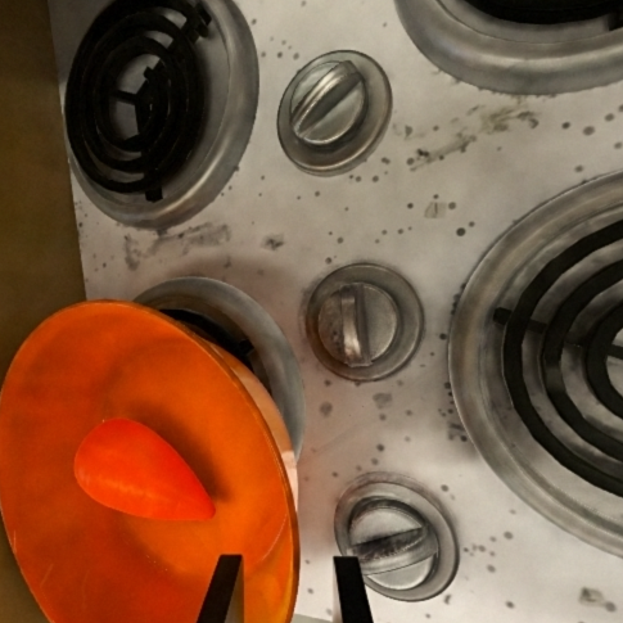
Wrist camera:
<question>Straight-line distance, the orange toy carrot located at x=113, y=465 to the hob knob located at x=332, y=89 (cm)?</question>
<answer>Straight line: 18cm.</answer>
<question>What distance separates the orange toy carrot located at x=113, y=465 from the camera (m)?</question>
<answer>Roughly 0.15m from the viewpoint.</answer>
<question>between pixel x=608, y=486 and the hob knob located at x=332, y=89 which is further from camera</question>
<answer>The hob knob located at x=332, y=89 is further away.</answer>
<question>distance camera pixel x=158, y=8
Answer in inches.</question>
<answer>Estimated at 7in.</answer>
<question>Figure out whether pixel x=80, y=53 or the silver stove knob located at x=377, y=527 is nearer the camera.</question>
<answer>Going with the silver stove knob located at x=377, y=527.</answer>
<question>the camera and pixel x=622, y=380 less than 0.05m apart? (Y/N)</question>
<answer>N</answer>
